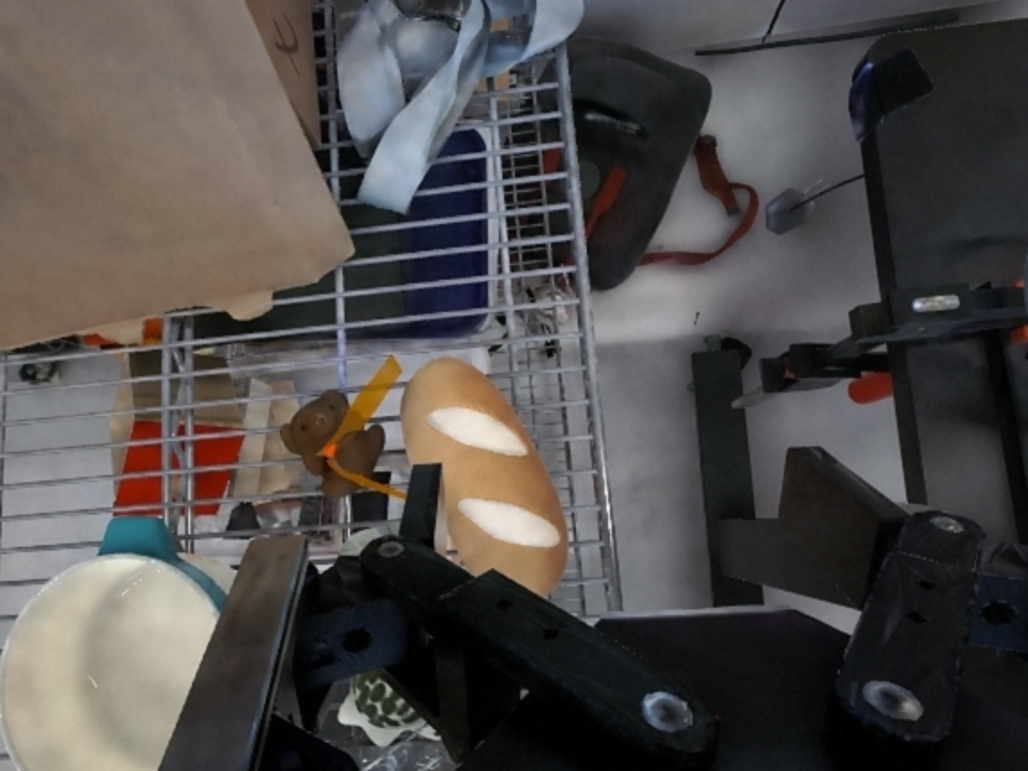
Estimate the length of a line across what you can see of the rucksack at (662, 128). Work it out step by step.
Real size: about 34.1 cm
Edges: (655, 55), (676, 263)
Apparent size = sqrt((676 - 655)^2 + (263 - 55)^2) = 209 px
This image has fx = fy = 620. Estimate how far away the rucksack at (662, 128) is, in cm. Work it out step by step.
Distance = focal length * real size / apparent size = 620 * 34.1 / 209 = 101.2 cm
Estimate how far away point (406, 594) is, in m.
0.101
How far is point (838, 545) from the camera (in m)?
0.134
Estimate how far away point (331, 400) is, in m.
0.355
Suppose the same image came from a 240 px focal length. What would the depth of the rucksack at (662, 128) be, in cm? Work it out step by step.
Distance = focal length * real size / apparent size = 240 * 34.1 / 209 = 39.2 cm
